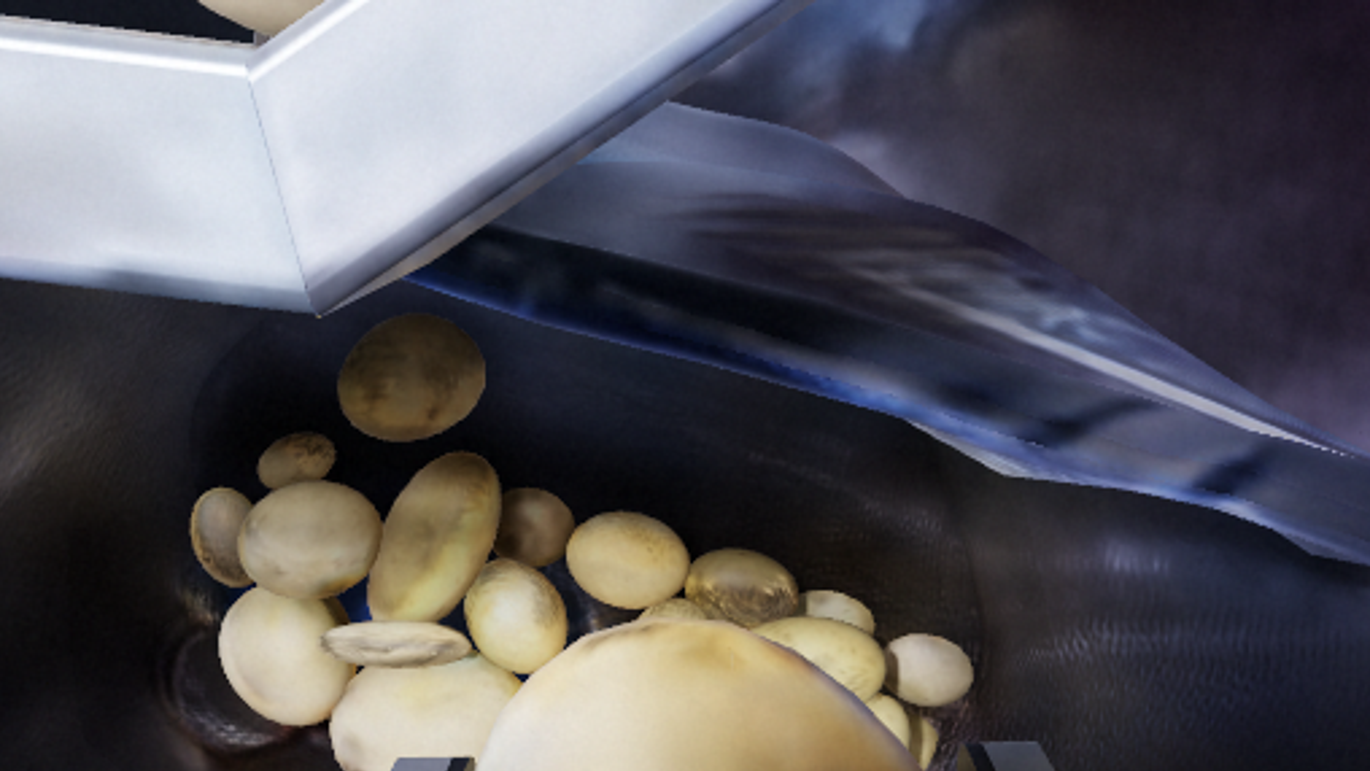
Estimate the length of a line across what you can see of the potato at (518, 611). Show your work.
True size: about 3.2 cm
Edges: (480, 650), (549, 581)
Size in pixels = sqrt((549 - 480)^2 + (650 - 581)^2) = 98 px
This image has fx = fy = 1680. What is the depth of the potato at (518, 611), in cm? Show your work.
Depth = focal length * true size / size in pixels = 1680 * 3.2 / 98 = 54.9 cm
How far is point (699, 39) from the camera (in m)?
0.173
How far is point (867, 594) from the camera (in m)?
0.566
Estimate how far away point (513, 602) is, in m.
0.547
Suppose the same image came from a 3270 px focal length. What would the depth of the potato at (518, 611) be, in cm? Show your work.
Depth = focal length * true size / size in pixels = 3270 * 3.2 / 98 = 106.8 cm
